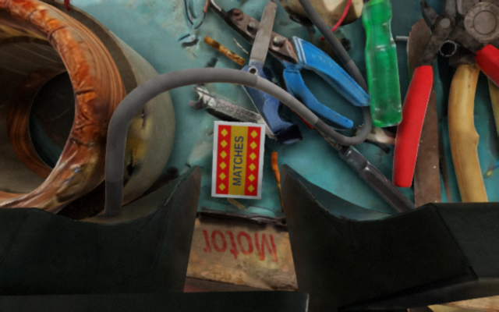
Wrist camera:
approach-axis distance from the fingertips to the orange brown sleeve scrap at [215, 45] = 7.4 centimeters
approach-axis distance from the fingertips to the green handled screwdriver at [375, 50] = 6.0 centimeters
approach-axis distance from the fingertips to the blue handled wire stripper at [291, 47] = 6.9 centimeters
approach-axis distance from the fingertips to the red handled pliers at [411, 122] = 2.3 centimeters
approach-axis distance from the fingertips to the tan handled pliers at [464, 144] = 1.5 centimeters
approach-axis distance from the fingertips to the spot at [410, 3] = 9.8 centimeters
